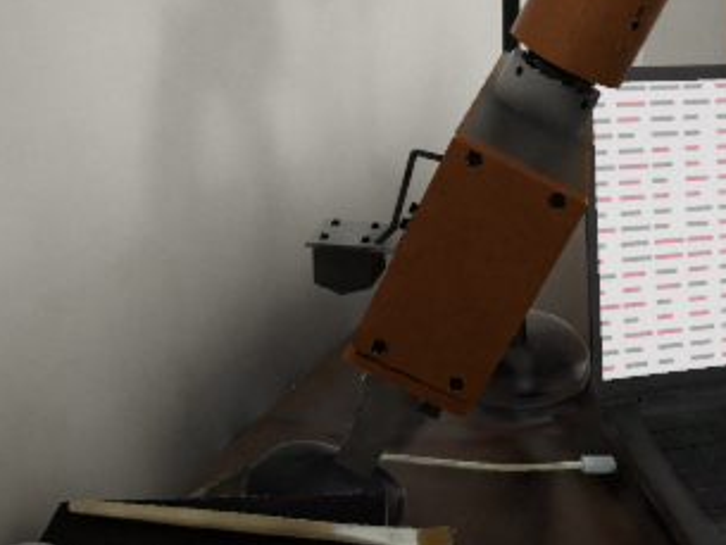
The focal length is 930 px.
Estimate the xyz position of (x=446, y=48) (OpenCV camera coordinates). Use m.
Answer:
(0.076, -0.202, 0.831)

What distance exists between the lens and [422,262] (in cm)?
27.8

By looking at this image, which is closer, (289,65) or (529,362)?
(289,65)

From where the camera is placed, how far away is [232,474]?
569mm

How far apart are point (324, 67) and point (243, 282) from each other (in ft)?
0.52

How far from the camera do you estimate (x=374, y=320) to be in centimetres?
28.9

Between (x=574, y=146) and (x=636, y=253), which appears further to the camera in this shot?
(x=636, y=253)

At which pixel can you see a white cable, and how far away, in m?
(608, 467), 0.553 m

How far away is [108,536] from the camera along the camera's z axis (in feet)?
1.41

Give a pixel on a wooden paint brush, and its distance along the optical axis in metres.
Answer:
(379, 536), 0.411 metres

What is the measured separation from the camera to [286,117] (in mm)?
598

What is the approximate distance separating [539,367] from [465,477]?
0.11 metres

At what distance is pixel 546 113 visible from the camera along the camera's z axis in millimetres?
311

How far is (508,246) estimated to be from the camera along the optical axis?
0.27m

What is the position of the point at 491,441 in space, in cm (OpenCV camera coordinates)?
(8.3, 10.8, 59.5)

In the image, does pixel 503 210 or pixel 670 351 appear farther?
pixel 670 351

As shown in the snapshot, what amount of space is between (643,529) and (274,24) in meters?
0.36

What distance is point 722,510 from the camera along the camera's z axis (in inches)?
19.25

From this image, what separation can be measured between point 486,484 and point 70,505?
23.3 centimetres
